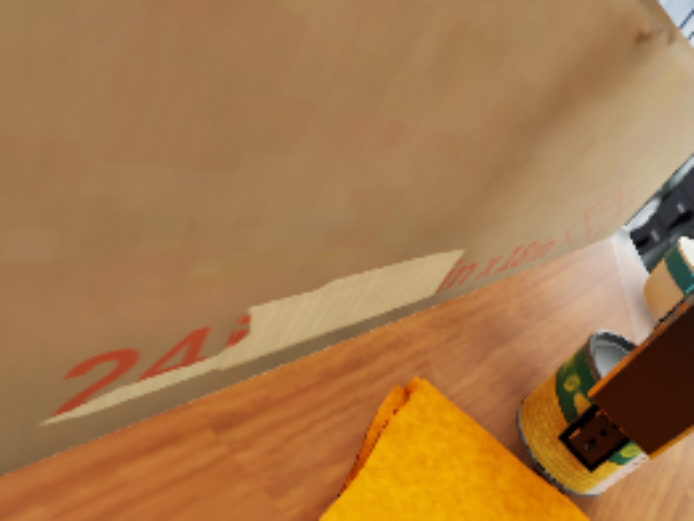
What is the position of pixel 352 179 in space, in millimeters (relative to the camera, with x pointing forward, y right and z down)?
(169, 7, -22)

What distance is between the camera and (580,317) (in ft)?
1.144

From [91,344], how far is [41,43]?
0.266 ft

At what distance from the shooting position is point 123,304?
0.154 metres

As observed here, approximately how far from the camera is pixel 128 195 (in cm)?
13.0

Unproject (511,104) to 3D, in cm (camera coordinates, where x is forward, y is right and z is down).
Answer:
(19.0, 6.4, -5.5)

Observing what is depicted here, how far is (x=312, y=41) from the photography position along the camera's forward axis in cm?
12.5

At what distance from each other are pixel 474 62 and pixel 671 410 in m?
0.123

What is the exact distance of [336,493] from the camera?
174 mm

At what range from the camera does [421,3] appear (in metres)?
0.133

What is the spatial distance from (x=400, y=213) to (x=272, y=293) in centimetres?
5.4

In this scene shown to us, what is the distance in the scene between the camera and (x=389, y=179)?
0.593 feet

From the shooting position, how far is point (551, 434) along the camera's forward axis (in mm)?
206

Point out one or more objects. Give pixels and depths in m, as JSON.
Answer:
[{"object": "tin can", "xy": [549, 402], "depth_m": 0.213}]
